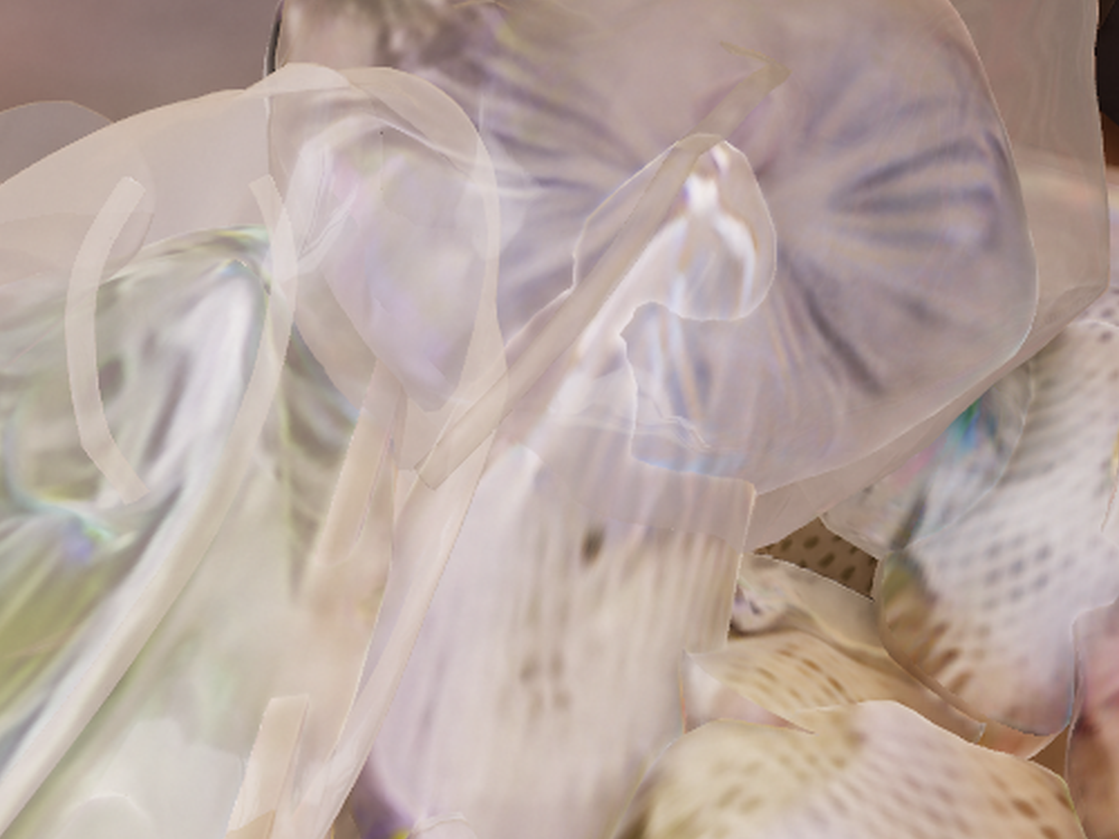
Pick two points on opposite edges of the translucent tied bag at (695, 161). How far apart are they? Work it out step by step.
Physical size: about 30.6 cm
Edges: (380, 179), (1102, 140)
Size in pixels = sqrt((1102 - 380)^2 + (179 - 140)^2) = 723 px
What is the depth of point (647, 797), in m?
0.587
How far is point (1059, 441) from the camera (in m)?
0.661
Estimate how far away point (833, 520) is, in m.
0.718
